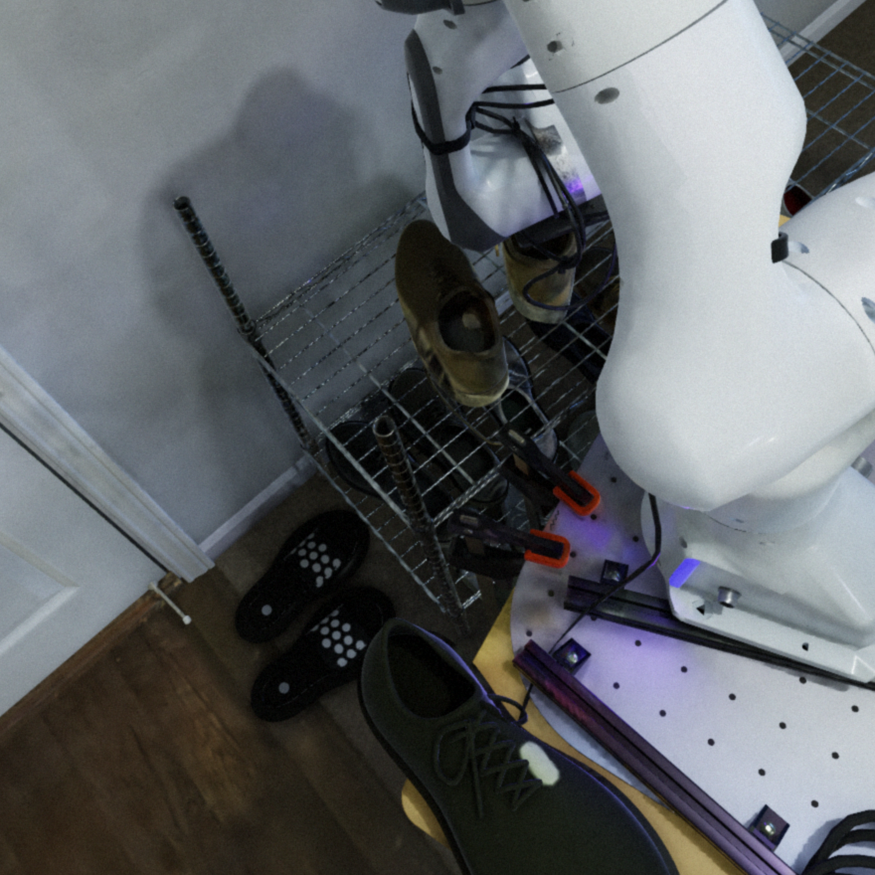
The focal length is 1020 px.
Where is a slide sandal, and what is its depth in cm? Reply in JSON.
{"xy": [337, 626], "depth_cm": 174.1}
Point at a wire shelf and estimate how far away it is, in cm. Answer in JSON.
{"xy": [250, 333], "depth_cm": 144.1}
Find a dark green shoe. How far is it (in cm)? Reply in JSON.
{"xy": [540, 861], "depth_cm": 75.0}
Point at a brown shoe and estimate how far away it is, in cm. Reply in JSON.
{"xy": [455, 297], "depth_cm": 137.1}
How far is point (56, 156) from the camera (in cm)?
108.0
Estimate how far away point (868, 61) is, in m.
2.160
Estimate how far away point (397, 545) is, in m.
1.842
